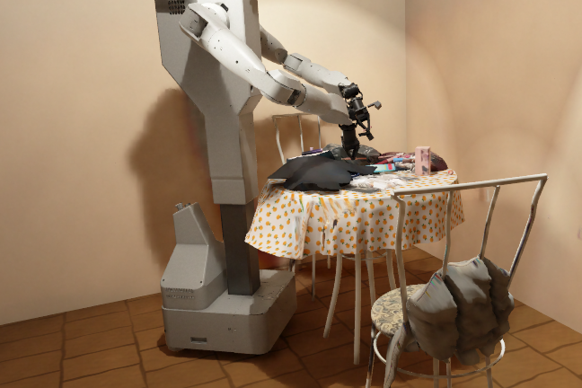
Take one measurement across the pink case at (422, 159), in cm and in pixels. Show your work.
True span ≈ 12.3 cm
Endpoints: (422, 146), (422, 175)
Span in the image = 175 − 146 = 29 px
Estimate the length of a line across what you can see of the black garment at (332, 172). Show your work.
True span ≈ 44.0 cm
Endpoints: (271, 174), (373, 172)
Span in the image = √((373 − 271)² + (174 − 172)²) = 102 px
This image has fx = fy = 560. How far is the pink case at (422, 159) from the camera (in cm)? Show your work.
Distance from the camera = focal length × true span ÷ span in the image = 560 × 12.3 ÷ 29 = 237.5 cm
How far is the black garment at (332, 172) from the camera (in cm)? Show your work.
Distance from the camera = focal length × true span ÷ span in the image = 560 × 44.0 ÷ 102 = 241.6 cm
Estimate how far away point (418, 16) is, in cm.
342.7
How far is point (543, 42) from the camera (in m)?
2.55
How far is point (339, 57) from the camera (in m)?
3.42
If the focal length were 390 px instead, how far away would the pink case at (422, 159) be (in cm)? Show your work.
Distance from the camera = focal length × true span ÷ span in the image = 390 × 12.3 ÷ 29 = 165.4 cm
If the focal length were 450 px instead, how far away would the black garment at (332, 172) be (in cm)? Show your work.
Distance from the camera = focal length × true span ÷ span in the image = 450 × 44.0 ÷ 102 = 194.1 cm
